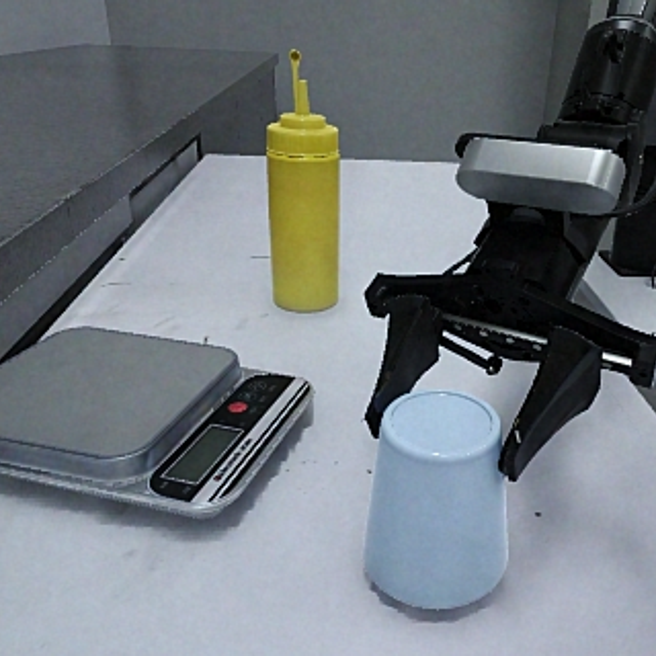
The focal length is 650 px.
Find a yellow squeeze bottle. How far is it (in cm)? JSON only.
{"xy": [312, 285], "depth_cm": 60.1}
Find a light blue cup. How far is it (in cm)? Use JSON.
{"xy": [433, 554], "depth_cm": 29.5}
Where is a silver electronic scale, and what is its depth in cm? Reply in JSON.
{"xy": [64, 419], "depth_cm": 37.6}
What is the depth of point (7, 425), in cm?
36.8
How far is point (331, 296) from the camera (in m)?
0.618
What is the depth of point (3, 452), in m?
0.357
